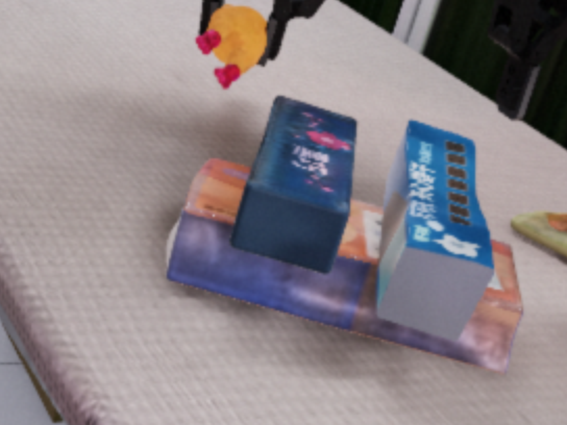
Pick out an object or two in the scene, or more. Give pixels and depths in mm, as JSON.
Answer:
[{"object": "blue snack package", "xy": [432, 173], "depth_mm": 776}, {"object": "dark blue box", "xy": [288, 184], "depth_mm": 686}, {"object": "rubber chicken", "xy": [247, 36], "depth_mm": 934}]

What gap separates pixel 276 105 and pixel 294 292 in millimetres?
131

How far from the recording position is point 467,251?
26.30 inches

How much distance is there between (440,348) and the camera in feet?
2.414

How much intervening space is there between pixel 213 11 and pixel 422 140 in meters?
0.215

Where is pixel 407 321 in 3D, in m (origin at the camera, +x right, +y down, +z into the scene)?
(0.063, 0.056, 0.666)

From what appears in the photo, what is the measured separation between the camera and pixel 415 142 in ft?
2.657

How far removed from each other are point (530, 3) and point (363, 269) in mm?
193

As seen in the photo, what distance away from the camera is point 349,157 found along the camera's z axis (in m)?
0.751

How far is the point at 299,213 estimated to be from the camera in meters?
0.678

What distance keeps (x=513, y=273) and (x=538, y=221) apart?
18.7 centimetres

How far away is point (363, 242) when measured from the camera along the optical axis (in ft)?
2.440

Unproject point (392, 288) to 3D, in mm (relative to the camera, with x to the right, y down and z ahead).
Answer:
(56, 39, 663)

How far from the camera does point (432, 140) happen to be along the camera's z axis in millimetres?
824

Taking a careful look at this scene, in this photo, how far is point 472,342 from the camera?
73.5 cm
